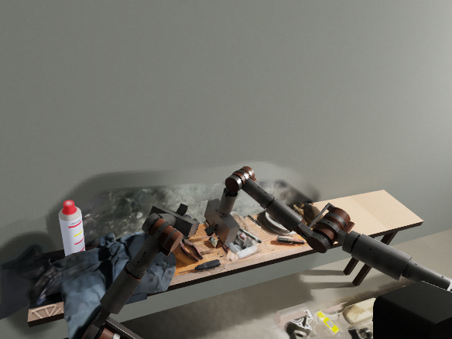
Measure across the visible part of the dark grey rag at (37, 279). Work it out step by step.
True size ≈ 19.5 cm
Edge pixels: (2, 294), (59, 271)
Size in the image = √((59 − 2)² + (294 − 271)²) = 61 px
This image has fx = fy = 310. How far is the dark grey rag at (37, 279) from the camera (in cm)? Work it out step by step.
Distance = focal length × true size ÷ size in the image = 310 × 19.5 ÷ 61 = 99.1 cm
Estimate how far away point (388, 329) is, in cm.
39.2
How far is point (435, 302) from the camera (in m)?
0.388
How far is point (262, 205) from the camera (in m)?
0.971
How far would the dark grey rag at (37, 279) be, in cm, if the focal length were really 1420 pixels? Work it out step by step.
Distance = focal length × true size ÷ size in the image = 1420 × 19.5 ÷ 61 = 453.9 cm
